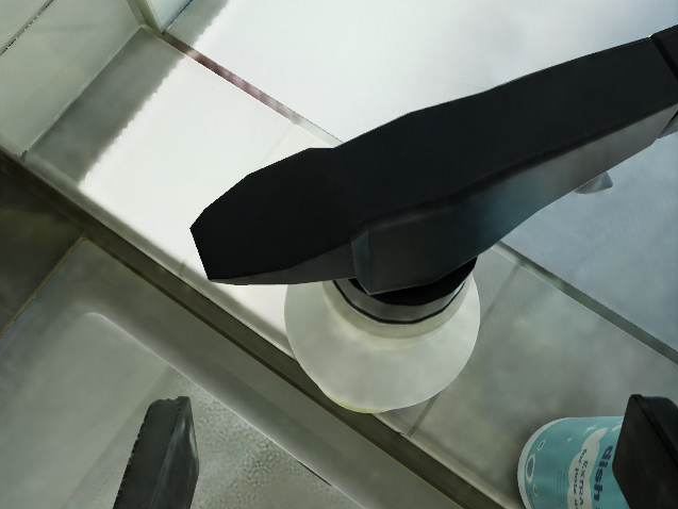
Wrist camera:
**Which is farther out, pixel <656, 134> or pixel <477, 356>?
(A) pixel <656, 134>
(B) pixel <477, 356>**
B

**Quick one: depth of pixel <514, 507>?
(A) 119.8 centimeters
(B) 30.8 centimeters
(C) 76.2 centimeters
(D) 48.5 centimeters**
B

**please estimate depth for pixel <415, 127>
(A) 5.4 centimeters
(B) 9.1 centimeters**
B

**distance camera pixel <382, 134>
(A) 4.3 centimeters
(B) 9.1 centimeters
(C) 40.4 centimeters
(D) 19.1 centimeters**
B

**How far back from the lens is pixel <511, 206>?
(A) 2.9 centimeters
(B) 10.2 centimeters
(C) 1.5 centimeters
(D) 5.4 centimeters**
B

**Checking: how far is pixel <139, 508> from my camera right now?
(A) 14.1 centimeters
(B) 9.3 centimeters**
B

